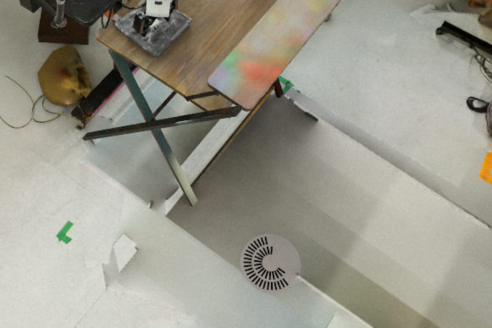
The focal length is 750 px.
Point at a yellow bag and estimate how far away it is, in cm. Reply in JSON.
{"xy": [59, 86], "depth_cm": 287.4}
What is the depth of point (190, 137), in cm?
289.2
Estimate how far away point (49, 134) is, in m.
2.838
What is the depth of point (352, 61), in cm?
316.6
